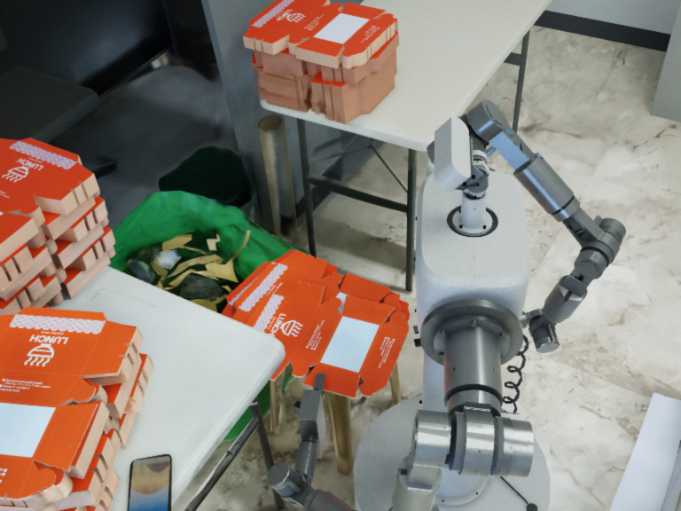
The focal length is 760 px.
Work out how far point 513,55 is from the camera's viewpoint. Roughly is fine. Answer: 3.2 m
Distance from camera: which is greater, point 413,444 or point 90,457? Answer: point 90,457
what's the real distance point 354,300 to point 413,444
Roughly is fine. Answer: 1.0 m
Guess how far point 238,298 is from the lens. Roughly is fine. Answer: 2.2 m
